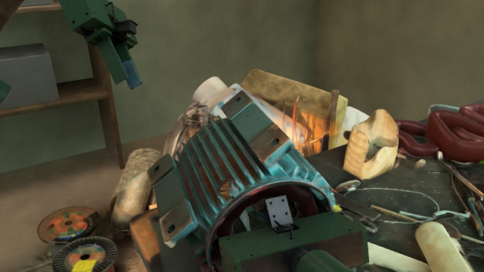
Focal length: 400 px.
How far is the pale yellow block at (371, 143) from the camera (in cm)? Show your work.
Real span: about 10.3 cm
Endpoints: (348, 138), (396, 150)
Span in pixels = sqrt((396 - 348)^2 + (150 - 138)^2) = 49 px
Distance from the camera = focal length * real span / span in pixels = 400 * 10.3 / 49 = 84.1 cm
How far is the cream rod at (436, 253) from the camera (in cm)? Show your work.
Real span: about 4.5 cm
Endpoints: (427, 259), (454, 243)
Span in pixels = sqrt((454 - 427)^2 + (259 - 243)^2) = 31 px
Distance from the camera = focal length * real span / span in pixels = 400 * 4.5 / 31 = 58.1 cm
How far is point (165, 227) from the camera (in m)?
0.495
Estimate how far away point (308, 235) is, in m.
0.442
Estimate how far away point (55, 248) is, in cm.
172.7
